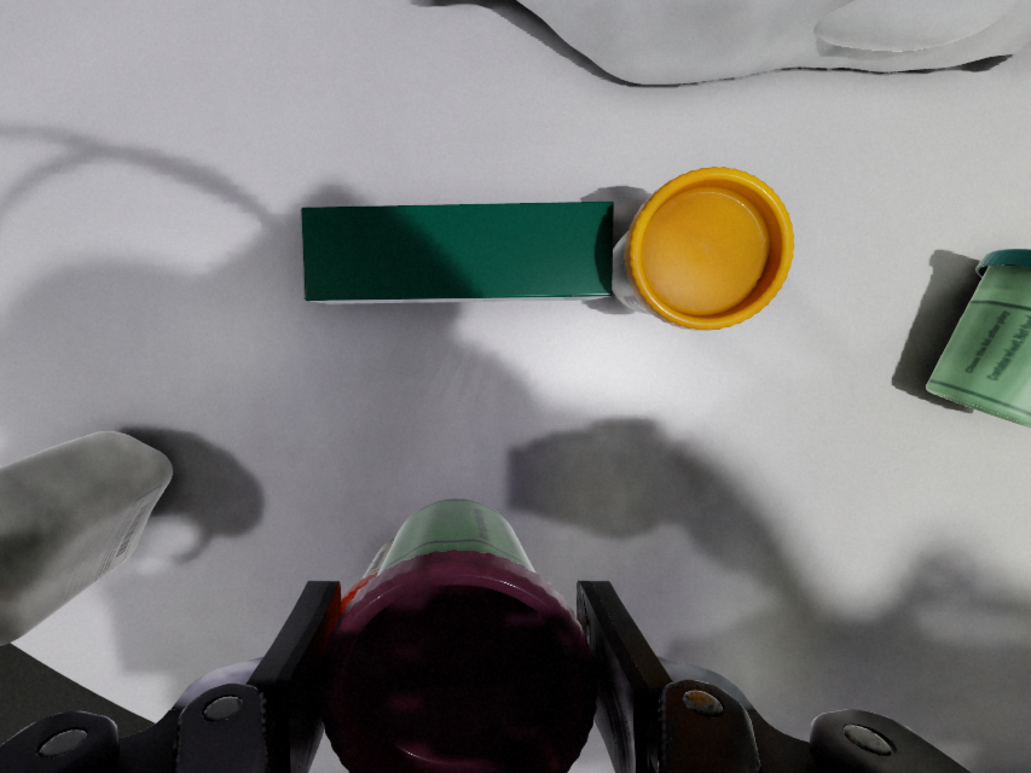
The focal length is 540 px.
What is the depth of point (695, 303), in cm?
17.9
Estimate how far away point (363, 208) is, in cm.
19.4
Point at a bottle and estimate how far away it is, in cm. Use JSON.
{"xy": [100, 497], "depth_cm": 19.0}
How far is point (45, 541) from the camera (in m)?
0.167
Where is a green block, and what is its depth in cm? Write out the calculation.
Position in the image: (339, 256)
Endpoints: (302, 255), (612, 250)
Size in the image = √((612 − 302)² + (255 − 250)²) = 310 px
Real size ≈ 11.1 cm
Depth = focal length × real size ÷ size in the image = 540 × 11.1 ÷ 310 = 19.3 cm
